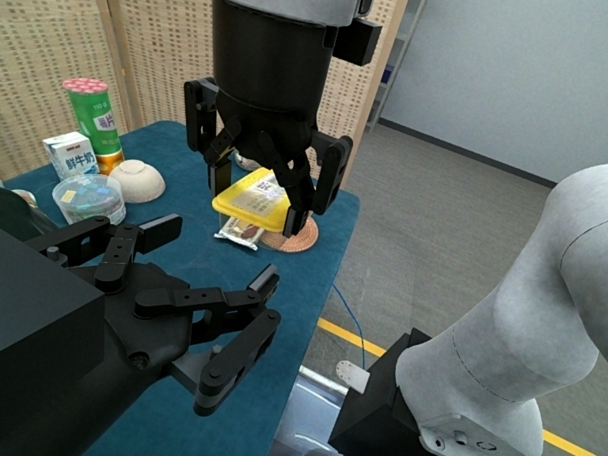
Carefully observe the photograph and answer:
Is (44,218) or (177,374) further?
(44,218)

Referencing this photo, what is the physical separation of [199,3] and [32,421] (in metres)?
1.100

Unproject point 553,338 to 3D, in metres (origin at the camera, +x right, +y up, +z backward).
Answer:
(0.254, -0.112, -0.278)

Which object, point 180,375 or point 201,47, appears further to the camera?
point 201,47

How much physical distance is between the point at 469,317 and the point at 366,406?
0.935ft

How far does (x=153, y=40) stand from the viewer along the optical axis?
875mm

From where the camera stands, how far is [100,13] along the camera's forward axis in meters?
0.782

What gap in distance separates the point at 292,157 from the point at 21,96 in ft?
3.133

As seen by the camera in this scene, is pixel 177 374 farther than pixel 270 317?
No

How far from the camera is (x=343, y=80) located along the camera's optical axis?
3.169 ft

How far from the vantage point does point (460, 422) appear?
363 millimetres

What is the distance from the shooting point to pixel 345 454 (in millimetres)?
623

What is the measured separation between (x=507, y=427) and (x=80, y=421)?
459 millimetres

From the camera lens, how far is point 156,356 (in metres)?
0.123

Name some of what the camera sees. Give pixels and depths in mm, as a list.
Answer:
- green canister [94,111]: 544 mm

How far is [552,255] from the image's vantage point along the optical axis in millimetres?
275

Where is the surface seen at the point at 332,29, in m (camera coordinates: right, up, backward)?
(0.017, 0.116, -0.160)

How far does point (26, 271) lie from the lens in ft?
0.204
